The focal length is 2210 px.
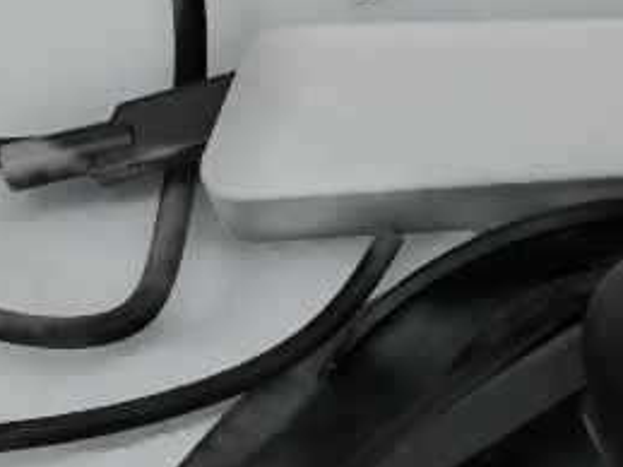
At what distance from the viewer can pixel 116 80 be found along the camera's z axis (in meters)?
0.340

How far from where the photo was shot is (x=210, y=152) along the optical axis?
0.308 meters

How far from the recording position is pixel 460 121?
30.6cm

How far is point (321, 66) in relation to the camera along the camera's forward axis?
310 mm

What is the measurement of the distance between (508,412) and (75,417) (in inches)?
2.51

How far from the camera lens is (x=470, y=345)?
0.322 m

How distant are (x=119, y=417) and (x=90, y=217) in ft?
0.122

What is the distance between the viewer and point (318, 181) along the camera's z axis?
12.03 inches

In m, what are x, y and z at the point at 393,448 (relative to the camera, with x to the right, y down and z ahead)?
(0.011, 0.028, 0.285)

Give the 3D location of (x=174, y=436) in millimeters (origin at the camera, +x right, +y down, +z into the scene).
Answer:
(-20, 30, 325)

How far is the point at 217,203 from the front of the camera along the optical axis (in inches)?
12.30

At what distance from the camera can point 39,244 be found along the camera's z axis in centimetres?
33.4

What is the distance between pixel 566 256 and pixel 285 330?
0.143 feet

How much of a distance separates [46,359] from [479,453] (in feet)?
0.252

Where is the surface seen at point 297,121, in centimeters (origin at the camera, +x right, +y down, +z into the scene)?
(-0.2, -1.6, 30.8)

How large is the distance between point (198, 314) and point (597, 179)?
6.5 cm

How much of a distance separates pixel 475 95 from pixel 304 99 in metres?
0.024

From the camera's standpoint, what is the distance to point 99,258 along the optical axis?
13.12 inches
